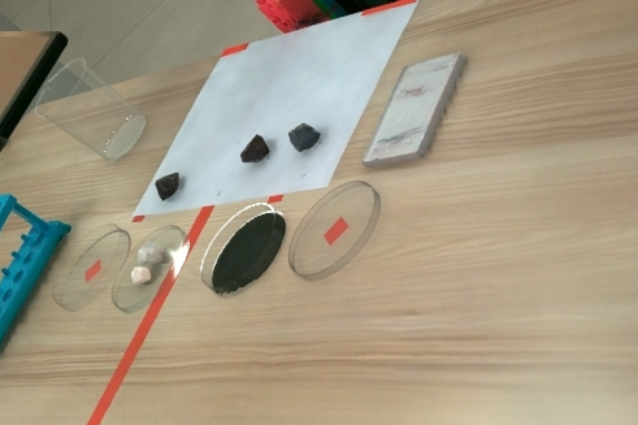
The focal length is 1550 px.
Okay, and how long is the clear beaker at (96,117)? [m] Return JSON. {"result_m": 0.12}
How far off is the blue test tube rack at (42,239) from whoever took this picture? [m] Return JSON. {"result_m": 1.60}
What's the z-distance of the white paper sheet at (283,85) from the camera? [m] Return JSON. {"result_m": 1.46}
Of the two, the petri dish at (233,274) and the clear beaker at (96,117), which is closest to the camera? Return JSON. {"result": "petri dish"}
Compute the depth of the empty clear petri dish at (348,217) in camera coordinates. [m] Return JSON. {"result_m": 1.24}
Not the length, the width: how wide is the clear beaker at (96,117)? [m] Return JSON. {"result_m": 0.06}
